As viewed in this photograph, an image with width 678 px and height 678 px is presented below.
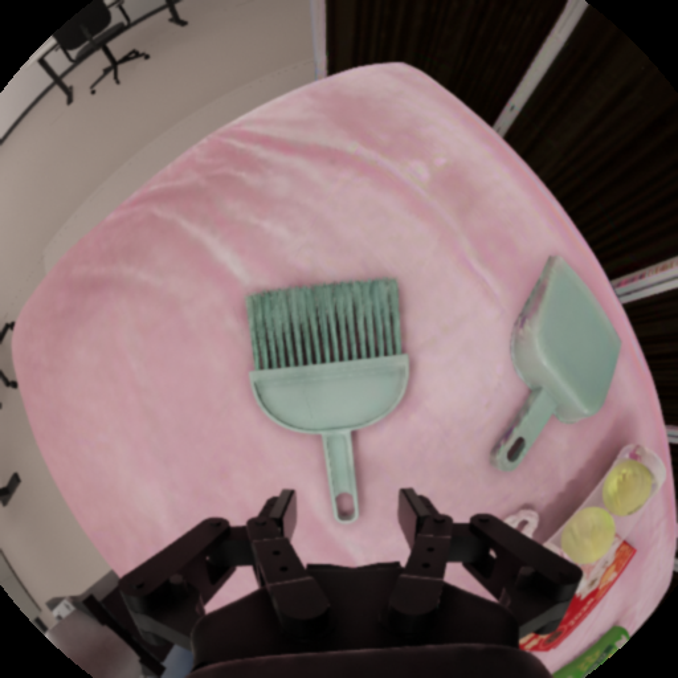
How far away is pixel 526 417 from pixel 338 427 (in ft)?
0.535

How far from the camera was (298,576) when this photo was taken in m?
0.060

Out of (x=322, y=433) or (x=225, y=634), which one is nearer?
(x=225, y=634)

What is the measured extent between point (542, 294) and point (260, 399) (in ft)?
0.852

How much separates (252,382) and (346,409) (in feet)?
0.244

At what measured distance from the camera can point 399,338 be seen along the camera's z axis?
0.218 m

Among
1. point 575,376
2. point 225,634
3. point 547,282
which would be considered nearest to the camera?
point 225,634

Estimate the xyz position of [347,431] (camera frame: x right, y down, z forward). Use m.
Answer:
(0.006, 0.069, 0.209)

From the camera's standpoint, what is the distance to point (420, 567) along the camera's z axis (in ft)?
0.206

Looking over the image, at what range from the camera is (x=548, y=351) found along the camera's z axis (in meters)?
0.198

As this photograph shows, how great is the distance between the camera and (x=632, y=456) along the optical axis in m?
0.175

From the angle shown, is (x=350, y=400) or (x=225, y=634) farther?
(x=350, y=400)

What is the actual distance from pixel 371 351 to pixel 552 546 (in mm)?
271

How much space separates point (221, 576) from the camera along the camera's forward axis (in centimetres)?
7.9

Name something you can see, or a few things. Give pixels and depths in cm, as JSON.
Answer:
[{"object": "pale green dustpan", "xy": [563, 359], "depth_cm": 19.8}, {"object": "pale green brush", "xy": [342, 409], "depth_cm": 21.3}, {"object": "clear tube", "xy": [605, 509], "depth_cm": 15.9}]

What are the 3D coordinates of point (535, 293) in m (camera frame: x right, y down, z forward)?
(0.187, -0.043, 0.227)

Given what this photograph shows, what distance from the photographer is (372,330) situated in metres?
0.218

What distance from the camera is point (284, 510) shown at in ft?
0.372
